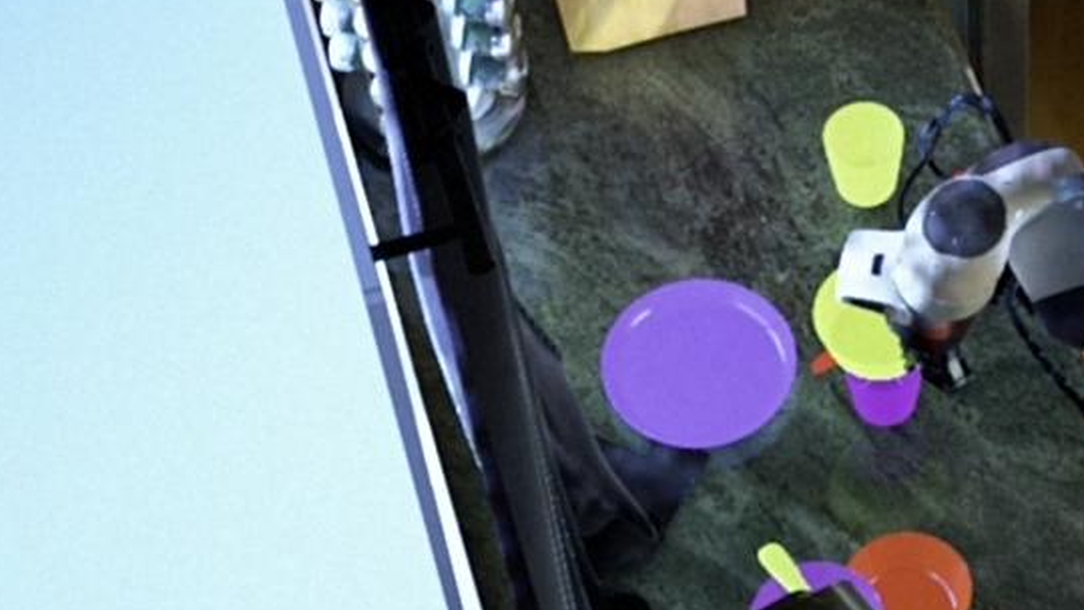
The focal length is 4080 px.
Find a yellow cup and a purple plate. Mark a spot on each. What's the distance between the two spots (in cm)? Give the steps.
Yellow cup: at (868, 135), depth ≈ 397.1 cm
Purple plate: at (663, 376), depth ≈ 389.0 cm
Gap across the image ≈ 30.8 cm
Depth gap = 397.1 - 389.0 = 8.1 cm
Straight-line distance = sqrt(gap across the image^2 + depth gap^2) = sqrt(30.8^2 + 8.1^2) = 31.8 cm
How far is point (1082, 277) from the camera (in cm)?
340.8
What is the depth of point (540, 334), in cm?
369.7
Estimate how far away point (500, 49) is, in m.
3.926
